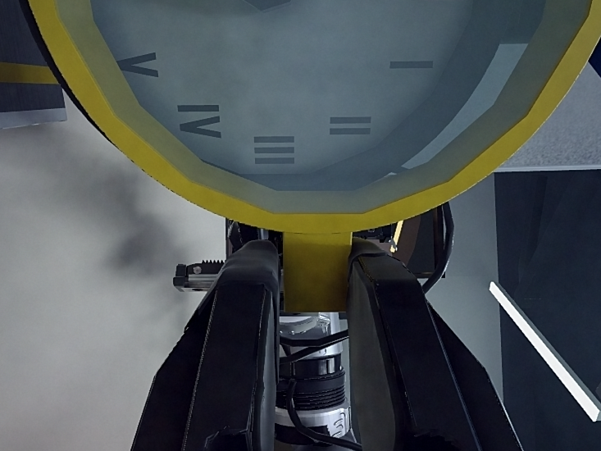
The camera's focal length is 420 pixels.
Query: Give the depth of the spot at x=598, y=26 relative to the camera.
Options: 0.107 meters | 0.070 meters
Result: 0.070 meters
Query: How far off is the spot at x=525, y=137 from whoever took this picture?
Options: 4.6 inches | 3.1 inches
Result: 3.1 inches
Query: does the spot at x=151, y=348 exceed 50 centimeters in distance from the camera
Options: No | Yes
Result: No
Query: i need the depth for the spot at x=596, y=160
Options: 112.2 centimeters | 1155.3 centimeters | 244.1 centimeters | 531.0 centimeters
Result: 112.2 centimeters
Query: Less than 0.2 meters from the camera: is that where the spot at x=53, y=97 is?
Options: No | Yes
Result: Yes
